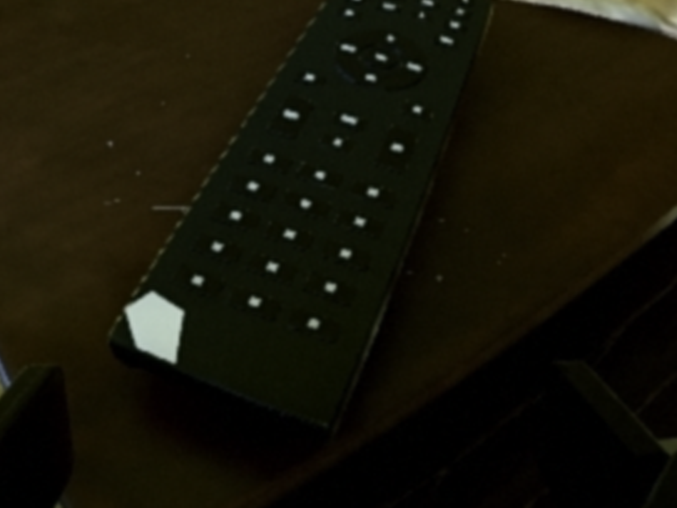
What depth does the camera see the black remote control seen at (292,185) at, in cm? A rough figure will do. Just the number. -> 18
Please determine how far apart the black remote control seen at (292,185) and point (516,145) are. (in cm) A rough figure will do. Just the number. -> 9
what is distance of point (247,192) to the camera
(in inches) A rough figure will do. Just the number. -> 7
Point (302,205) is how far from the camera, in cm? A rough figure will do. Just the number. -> 17
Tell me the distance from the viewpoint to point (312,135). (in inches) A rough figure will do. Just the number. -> 7
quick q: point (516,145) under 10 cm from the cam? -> no
